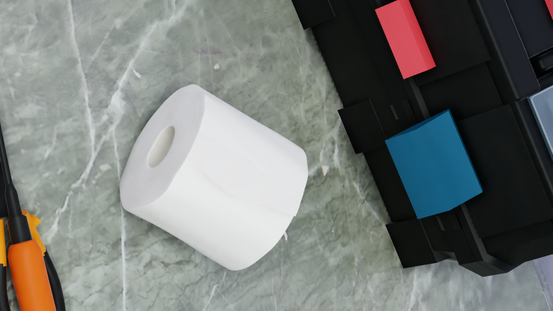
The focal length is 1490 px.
Query: Which is nearer in depth, the point at (363, 139) or the white paper towel roll seen at (195, 153)?
a) the point at (363, 139)
b) the white paper towel roll seen at (195, 153)
Result: b
Query: Which is nearer in depth, the point at (209, 128) or the point at (360, 112)?
a) the point at (360, 112)
b) the point at (209, 128)
Result: b
Query: Report the depth value at the point at (108, 132).
a) 514.7 cm
b) 1077.6 cm
c) 117.5 cm
d) 245.9 cm
Result: c
